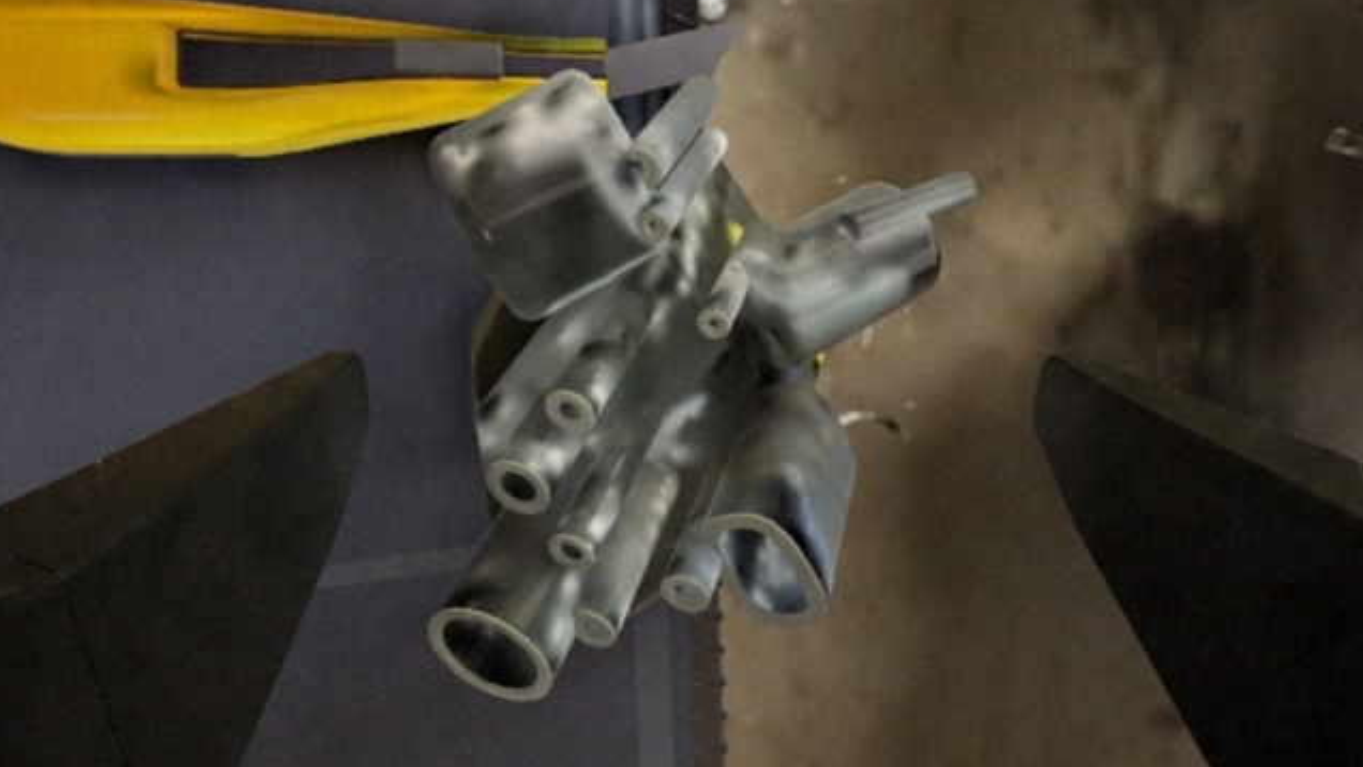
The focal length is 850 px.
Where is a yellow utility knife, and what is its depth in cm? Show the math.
Pixel: (178, 88)
Endpoints: (275, 154), (281, 11)
Size in the image = sqrt((281 - 275)^2 + (154 - 11)^2) = 143 px
True size: about 2.3 cm
Distance = focal length * true size / size in the image = 850 * 2.3 / 143 = 13.7 cm
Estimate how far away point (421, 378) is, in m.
0.160
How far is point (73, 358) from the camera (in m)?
0.148
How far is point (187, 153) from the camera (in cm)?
13.8
